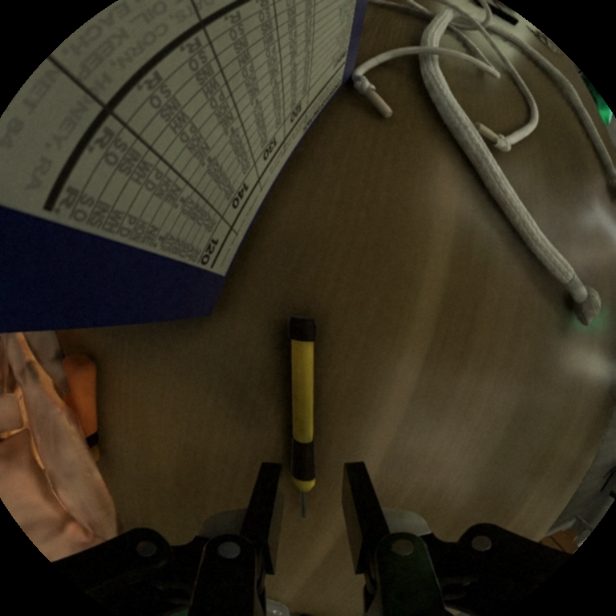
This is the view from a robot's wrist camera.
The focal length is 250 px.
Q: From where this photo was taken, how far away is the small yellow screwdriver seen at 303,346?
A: 3.7 inches
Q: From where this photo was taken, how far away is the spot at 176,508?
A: 4.3 inches
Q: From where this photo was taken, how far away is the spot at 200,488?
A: 4.3 inches
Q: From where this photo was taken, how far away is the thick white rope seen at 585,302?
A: 3.3 inches
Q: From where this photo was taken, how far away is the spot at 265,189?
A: 3.5 inches
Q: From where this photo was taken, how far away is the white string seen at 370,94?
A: 3.7 inches
